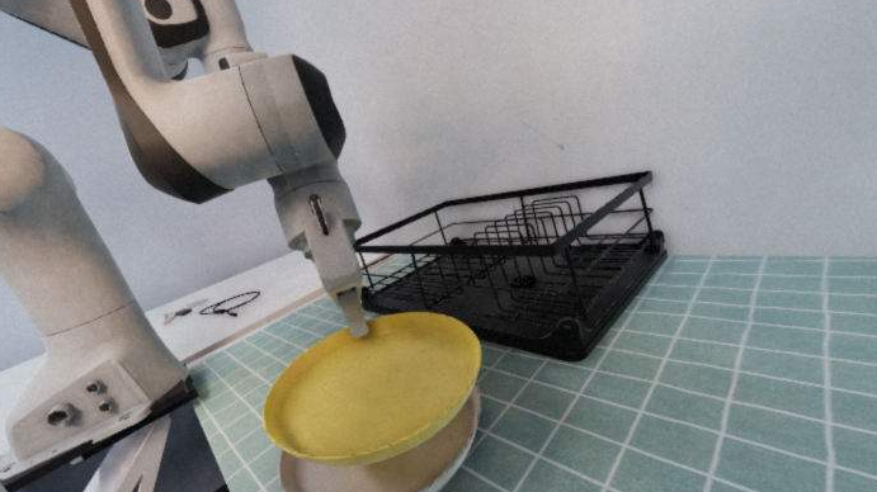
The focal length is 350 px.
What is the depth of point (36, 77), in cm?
104.8
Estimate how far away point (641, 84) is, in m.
0.478
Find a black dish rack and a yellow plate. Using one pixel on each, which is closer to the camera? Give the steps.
Black dish rack: pixel (590, 291), depth ≈ 47.3 cm
Yellow plate: pixel (414, 377), depth ≈ 30.2 cm
Depths: 30.2 < 47.3
Closer to the camera: yellow plate
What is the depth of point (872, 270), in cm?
36.6
